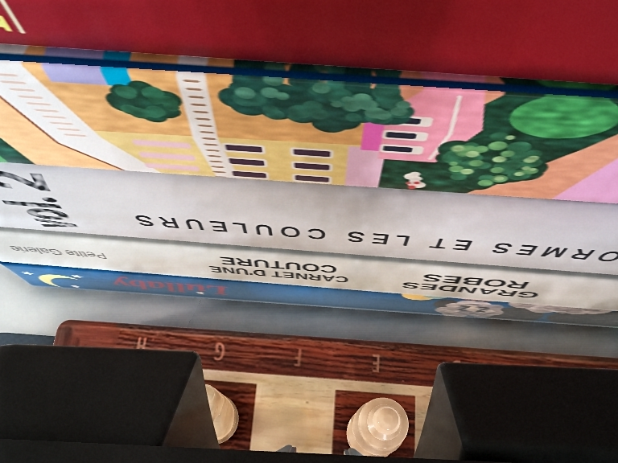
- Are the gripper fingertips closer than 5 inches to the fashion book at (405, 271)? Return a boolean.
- true
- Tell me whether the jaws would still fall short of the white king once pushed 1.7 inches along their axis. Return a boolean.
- false
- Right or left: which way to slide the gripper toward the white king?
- right
